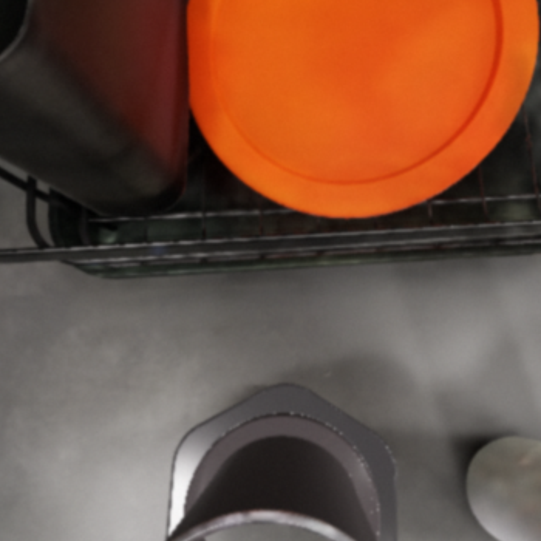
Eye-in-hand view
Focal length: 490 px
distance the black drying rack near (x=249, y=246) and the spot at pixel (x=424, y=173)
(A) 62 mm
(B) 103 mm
(B) 103 mm
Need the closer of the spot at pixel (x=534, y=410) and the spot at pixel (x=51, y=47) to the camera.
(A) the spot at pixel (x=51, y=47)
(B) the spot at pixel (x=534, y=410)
(A) the spot at pixel (x=51, y=47)
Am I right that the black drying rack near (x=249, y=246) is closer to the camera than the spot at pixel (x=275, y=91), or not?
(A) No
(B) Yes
(B) Yes
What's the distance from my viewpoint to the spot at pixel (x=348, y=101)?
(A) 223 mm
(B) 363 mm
(A) 223 mm
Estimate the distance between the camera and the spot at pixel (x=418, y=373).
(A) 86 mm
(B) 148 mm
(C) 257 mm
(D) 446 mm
(C) 257 mm
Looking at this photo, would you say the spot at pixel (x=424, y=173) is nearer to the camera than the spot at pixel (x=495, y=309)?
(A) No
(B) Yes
(B) Yes
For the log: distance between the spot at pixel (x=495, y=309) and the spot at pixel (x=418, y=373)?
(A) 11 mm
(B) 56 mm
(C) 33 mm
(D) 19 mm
(B) 56 mm
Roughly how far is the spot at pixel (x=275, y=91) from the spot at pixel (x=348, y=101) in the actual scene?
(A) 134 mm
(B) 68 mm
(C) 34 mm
(C) 34 mm
